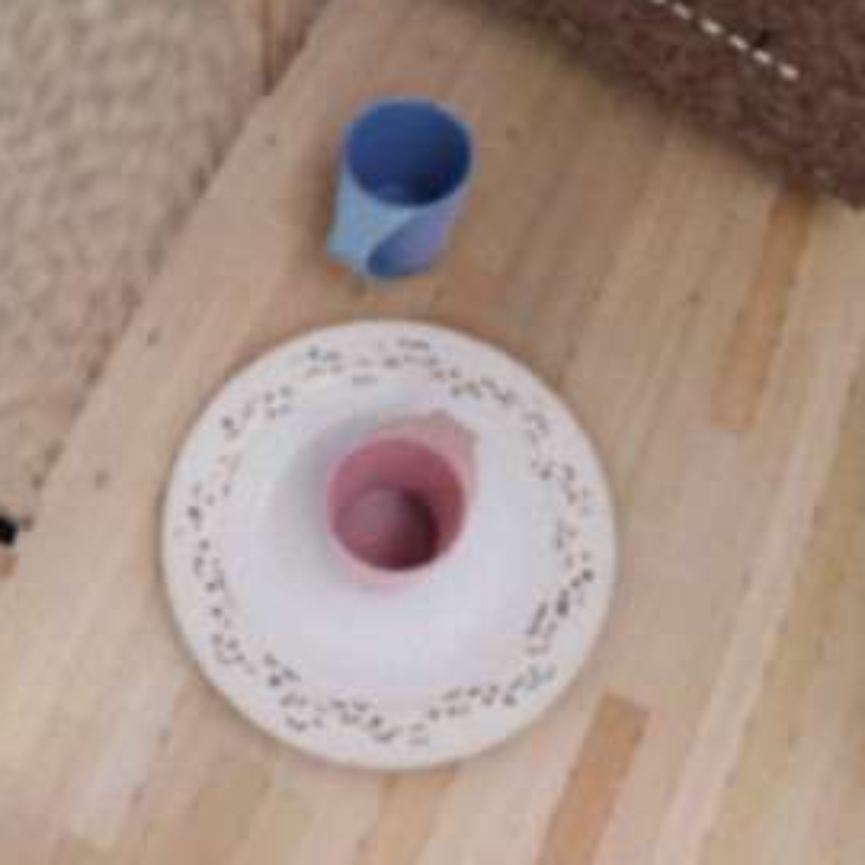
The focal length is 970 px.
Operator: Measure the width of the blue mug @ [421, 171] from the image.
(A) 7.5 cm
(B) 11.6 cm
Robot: A
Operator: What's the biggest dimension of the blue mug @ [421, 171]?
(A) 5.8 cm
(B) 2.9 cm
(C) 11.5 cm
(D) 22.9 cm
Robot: C
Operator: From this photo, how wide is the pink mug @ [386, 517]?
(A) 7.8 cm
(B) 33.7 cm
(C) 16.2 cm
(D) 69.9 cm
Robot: A
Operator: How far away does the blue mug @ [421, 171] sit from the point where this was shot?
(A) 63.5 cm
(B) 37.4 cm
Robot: A
